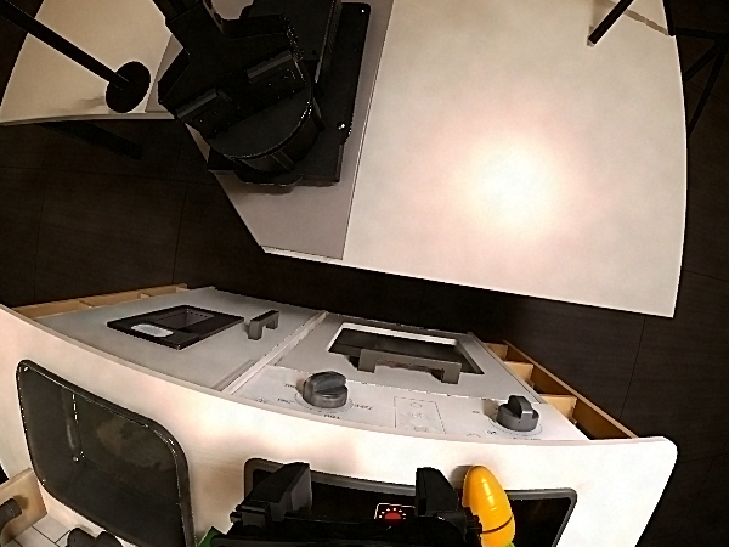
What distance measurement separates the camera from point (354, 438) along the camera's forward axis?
0.817 ft

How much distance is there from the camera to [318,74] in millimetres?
297

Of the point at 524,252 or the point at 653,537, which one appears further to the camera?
the point at 653,537

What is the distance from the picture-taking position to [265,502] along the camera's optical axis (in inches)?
4.75

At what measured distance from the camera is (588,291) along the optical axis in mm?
350

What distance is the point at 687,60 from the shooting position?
0.699 meters

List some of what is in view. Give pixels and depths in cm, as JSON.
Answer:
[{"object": "oven door", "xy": [367, 362], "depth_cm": 41.7}, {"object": "oven knob", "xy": [320, 387], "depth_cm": 30.3}, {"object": "sink", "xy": [103, 471], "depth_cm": 33.6}]

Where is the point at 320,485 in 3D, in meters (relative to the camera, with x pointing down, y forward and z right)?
(0.161, 0.249, -0.036)

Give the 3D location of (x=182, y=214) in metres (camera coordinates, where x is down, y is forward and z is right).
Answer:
(-0.140, 0.824, -0.447)

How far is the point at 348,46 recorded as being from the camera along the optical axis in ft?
1.065

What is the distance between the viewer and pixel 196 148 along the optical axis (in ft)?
2.673

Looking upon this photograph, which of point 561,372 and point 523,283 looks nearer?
point 523,283

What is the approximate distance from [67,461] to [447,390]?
0.487 meters

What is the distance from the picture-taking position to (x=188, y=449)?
26.0cm

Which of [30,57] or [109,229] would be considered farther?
[109,229]

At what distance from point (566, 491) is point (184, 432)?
1.043ft

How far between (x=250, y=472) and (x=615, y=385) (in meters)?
0.909

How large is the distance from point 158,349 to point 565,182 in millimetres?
467
